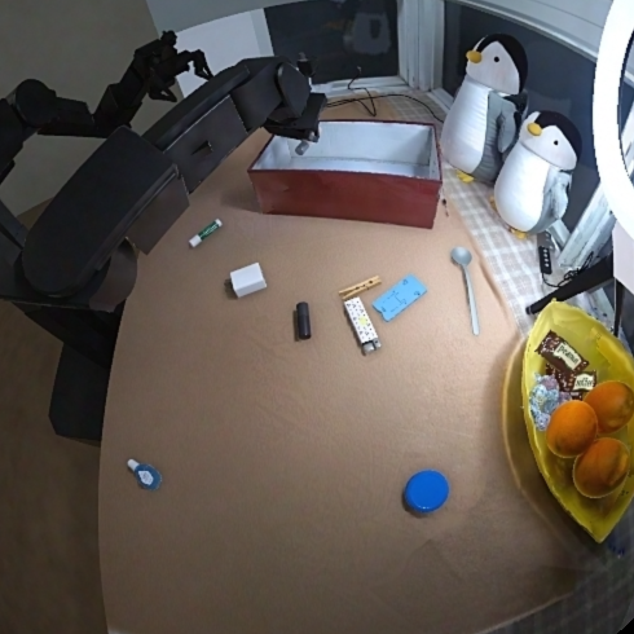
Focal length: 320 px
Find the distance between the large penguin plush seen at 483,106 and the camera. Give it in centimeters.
42.7 centimeters
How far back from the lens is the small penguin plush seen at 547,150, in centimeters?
33.7 centimeters
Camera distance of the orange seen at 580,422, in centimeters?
25.9 centimeters
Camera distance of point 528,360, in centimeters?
34.6 centimeters
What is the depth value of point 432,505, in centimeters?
29.7 centimeters
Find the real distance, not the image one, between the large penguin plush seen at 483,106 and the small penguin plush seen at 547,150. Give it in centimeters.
16.5 centimeters
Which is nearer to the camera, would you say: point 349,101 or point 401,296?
point 401,296
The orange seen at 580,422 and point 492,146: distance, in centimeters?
48.4 centimeters
